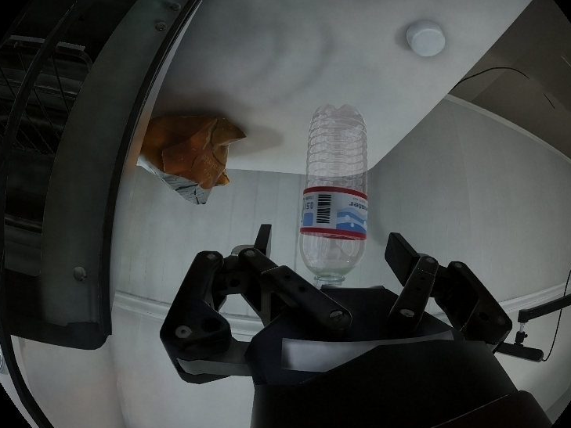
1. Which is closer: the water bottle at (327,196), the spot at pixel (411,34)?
Pretty sure it's the spot at pixel (411,34).
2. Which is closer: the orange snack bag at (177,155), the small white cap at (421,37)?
Pretty sure it's the small white cap.
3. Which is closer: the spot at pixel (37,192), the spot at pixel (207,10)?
Pretty sure it's the spot at pixel (207,10).
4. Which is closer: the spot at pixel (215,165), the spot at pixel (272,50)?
Pretty sure it's the spot at pixel (272,50).
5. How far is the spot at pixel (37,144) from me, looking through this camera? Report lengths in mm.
About 158 mm from the camera.
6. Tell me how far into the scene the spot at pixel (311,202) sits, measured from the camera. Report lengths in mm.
The depth is 203 mm.
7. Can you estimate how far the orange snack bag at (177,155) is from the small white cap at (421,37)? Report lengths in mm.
267 mm
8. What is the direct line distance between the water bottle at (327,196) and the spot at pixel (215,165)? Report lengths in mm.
188 mm or so.
